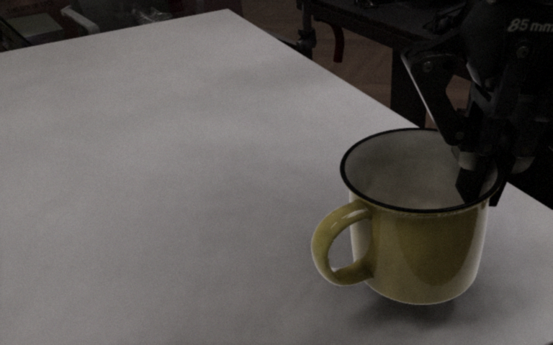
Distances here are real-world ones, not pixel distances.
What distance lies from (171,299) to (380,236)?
180 millimetres

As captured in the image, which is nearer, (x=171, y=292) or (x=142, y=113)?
(x=171, y=292)

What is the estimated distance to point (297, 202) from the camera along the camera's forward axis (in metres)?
0.445

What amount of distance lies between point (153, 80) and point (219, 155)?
13.50 inches

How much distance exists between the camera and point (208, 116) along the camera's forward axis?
65.1cm

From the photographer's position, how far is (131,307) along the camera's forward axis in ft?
1.150

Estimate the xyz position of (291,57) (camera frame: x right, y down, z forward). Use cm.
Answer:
(2.8, -21.8, 84.1)

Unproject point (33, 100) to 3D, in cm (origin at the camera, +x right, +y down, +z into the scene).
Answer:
(-43.2, -12.7, 79.3)

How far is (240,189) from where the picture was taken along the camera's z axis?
1.564 ft

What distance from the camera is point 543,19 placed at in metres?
0.219

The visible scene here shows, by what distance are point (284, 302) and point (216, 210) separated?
0.143 metres

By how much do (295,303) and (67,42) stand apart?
1.072 meters

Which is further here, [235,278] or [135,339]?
[235,278]

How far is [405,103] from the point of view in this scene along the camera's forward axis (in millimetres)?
856

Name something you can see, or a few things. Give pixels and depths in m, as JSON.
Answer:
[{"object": "yellow cup", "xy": [419, 174], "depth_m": 0.328}]

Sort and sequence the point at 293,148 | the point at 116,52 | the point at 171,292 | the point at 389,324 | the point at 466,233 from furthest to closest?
the point at 116,52 > the point at 293,148 > the point at 171,292 > the point at 389,324 > the point at 466,233

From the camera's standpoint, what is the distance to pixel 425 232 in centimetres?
25.4

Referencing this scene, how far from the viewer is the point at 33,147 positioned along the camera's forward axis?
62.5 centimetres
